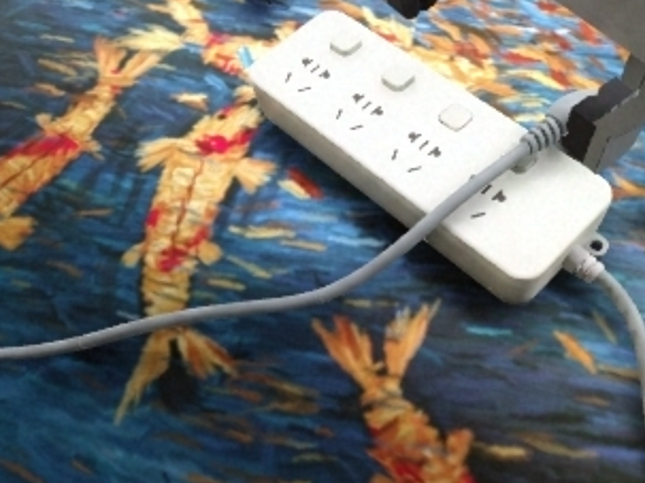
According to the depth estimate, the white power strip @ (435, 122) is 27.3 centimetres from the camera.
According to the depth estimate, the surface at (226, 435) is 23.4 centimetres from the camera.
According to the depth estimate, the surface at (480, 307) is 24.1 centimetres from the camera.
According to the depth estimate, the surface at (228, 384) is 24.8 centimetres from the camera.
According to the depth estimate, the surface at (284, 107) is 30.2 centimetres from the camera.
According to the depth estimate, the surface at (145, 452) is 23.8 centimetres from the camera.
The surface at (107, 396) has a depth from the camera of 25.8 centimetres.
